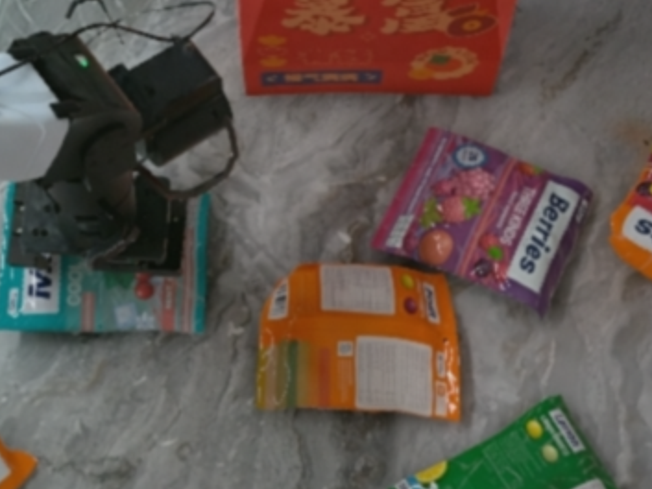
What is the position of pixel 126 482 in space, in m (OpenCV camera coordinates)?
(-0.148, 0.177, 1.041)

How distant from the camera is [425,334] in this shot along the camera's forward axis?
107.8cm

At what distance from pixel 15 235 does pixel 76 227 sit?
0.081m

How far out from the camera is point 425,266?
1123mm

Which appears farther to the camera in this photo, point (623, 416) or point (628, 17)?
point (628, 17)

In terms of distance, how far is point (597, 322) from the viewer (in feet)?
3.633

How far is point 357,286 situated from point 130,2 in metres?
0.337

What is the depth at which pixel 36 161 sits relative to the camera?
32.41 inches

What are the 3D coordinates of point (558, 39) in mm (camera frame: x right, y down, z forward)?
(201, -177, 1219)

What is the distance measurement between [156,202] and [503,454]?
0.315 meters

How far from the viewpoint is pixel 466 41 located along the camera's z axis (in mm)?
1107

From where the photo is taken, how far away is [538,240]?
3.618ft

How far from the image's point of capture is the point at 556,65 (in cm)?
120.8

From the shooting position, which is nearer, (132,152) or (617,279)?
(132,152)

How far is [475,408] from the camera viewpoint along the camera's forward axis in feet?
3.523

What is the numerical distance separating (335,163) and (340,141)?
2.1cm

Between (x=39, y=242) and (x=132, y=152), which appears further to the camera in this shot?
(x=39, y=242)
